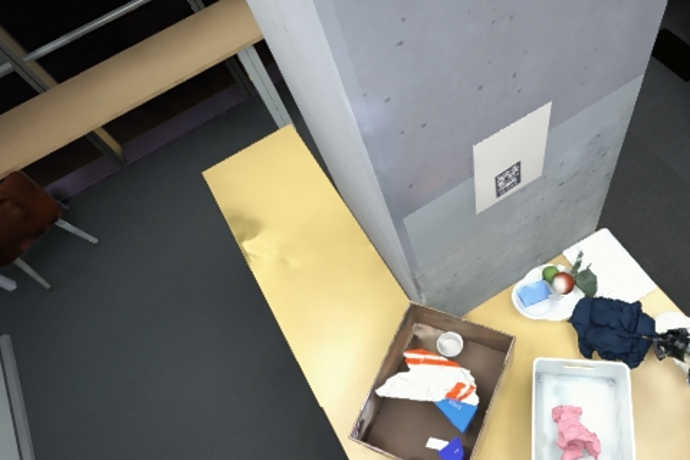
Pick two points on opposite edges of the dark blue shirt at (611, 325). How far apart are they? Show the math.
True size ≈ 20.6 cm
Opposite edges: (604, 359), (618, 299)
Size in pixels = √((618 − 604)² + (359 − 299)²) = 62 px
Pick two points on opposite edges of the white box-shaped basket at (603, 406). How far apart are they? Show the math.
True size ≈ 32.6 cm
Opposite edges: (531, 426), (633, 426)
Size in pixels = 633 − 531 = 102 px
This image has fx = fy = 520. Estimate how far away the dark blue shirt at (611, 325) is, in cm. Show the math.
Depth = focal length × true size ÷ size in pixels = 520 × 20.6 ÷ 62 = 172.8 cm
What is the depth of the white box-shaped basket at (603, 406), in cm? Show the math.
Depth = focal length × true size ÷ size in pixels = 520 × 32.6 ÷ 102 = 166.2 cm
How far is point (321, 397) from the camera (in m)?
1.903
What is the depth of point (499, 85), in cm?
105.2
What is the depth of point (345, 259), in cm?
214.4
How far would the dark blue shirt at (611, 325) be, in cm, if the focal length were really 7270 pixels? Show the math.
Depth = focal length × true size ÷ size in pixels = 7270 × 20.6 ÷ 62 = 2415.5 cm
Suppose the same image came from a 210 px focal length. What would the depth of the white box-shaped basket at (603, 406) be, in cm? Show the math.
Depth = focal length × true size ÷ size in pixels = 210 × 32.6 ÷ 102 = 67.1 cm
